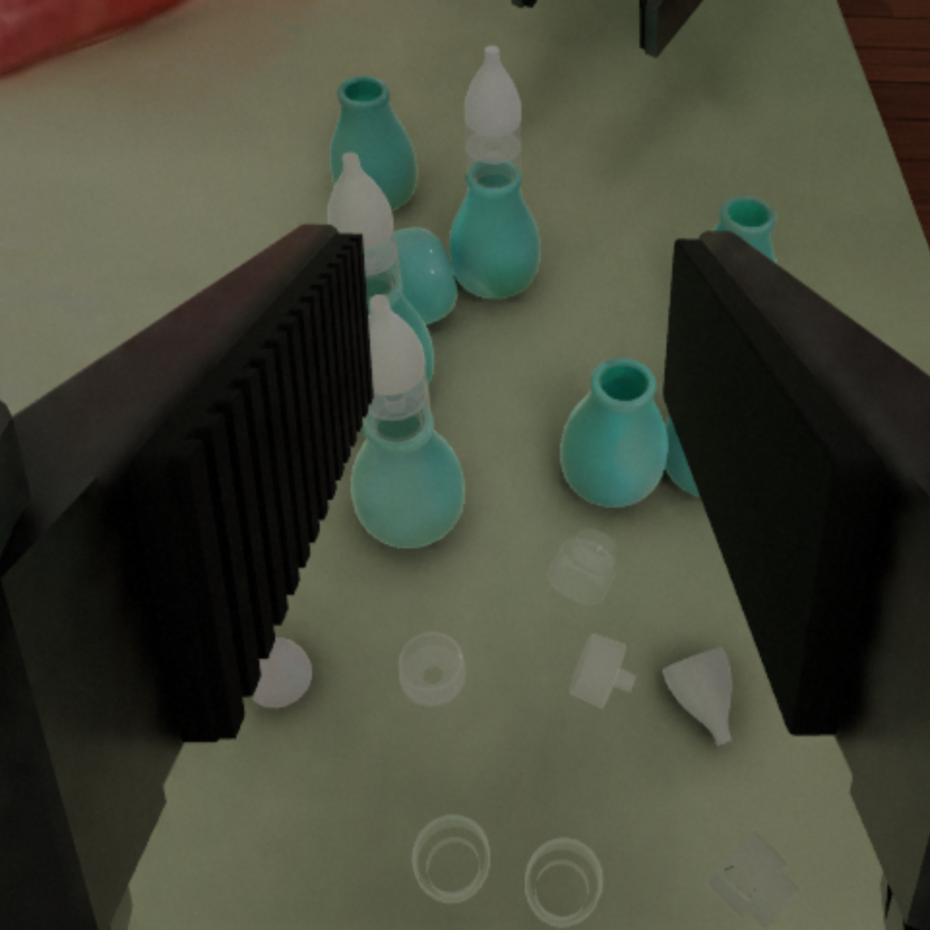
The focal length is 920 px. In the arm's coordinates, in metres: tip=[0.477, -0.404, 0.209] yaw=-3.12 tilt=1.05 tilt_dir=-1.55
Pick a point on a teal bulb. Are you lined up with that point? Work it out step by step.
Teal bulb: at (491, 266)
Spot straight below the gripper: (512, 780)
Error right in the picture ~ -0.011 m
Error up in the picture ~ 0.189 m
Picture right, in the arm's axes = (cos(yaw), sin(yaw)) = (cos(-3.12), sin(-3.12)) = (-1.000, -0.022)
Picture up, in the arm's axes = (-sin(yaw), cos(yaw)) = (0.022, -1.000)
Move = error right * picture right + error up * picture up = -0.011 * (-1.000, -0.022) + 0.189 * (0.022, -1.000) = (0.015, -0.189) m
New position = tip + move = (0.477, -0.404) + (0.015, -0.189) = (0.492, -0.593) m
Distance to move = sqrt(0.015**2 + (-0.189)**2) = 0.190 m
Lined up (within 0.02 m)? 0.190 >= 0.02, so no
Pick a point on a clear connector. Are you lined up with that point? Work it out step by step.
Clear connector: at (746, 892)
Spot straight below the gripper: (512, 780)
Error right in the picture ~ 0.060 m
Error up in the picture ~ -0.034 m
Picture right, in the arm's axes = (cos(yaw), sin(yaw)) = (cos(-3.12), sin(-3.12)) = (-1.000, -0.022)
Picture up, in the arm's axes = (-sin(yaw), cos(yaw)) = (0.022, -1.000)
Move = error right * picture right + error up * picture up = 0.060 * (-1.000, -0.022) + (-0.034) * (0.022, -1.000) = (-0.061, 0.033) m
New position = tip + move = (0.477, -0.404) + (-0.061, 0.033) = (0.416, -0.371) m
Distance to move = sqrt((-0.061)**2 + 0.033**2) = 0.069 m
Lined up (within 0.02 m)? 0.069 >= 0.02, so no
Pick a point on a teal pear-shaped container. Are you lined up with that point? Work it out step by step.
Teal pear-shaped container: at (632, 442)
Spot straight below the gripper: (512, 780)
Error right in the picture ~ 0.036 m
Error up in the picture ~ 0.095 m
Picture right, in the arm's axes = (cos(yaw), sin(yaw)) = (cos(-3.12), sin(-3.12)) = (-1.000, -0.022)
Picture up, in the arm's axes = (-sin(yaw), cos(yaw)) = (0.022, -1.000)
Move = error right * picture right + error up * picture up = 0.036 * (-1.000, -0.022) + 0.095 * (0.022, -1.000) = (-0.034, -0.096) m
New position = tip + move = (0.477, -0.404) + (-0.034, -0.096) = (0.443, -0.500) m
Distance to move = sqrt((-0.034)**2 + (-0.096)**2) = 0.102 m
Lined up (within 0.02 m)? 0.102 >= 0.02, so no
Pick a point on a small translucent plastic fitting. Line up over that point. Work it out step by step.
Small translucent plastic fitting: at (603, 659)
Spot straight below the gripper: (512, 780)
Error right in the picture ~ 0.026 m
Error up in the picture ~ 0.028 m
Picture right, in the arm's axes = (cos(yaw), sin(yaw)) = (cos(-3.12), sin(-3.12)) = (-1.000, -0.022)
Picture up, in the arm's axes = (-sin(yaw), cos(yaw)) = (0.022, -1.000)
Move = error right * picture right + error up * picture up = 0.026 * (-1.000, -0.022) + 0.028 * (0.022, -1.000) = (-0.025, -0.029) m
New position = tip + move = (0.477, -0.404) + (-0.025, -0.029) = (0.452, -0.433) m
Distance to move = sqrt((-0.025)**2 + (-0.029)**2) = 0.038 m
Lined up to begin with (within 0.02 m)? 0.038 >= 0.02, so no
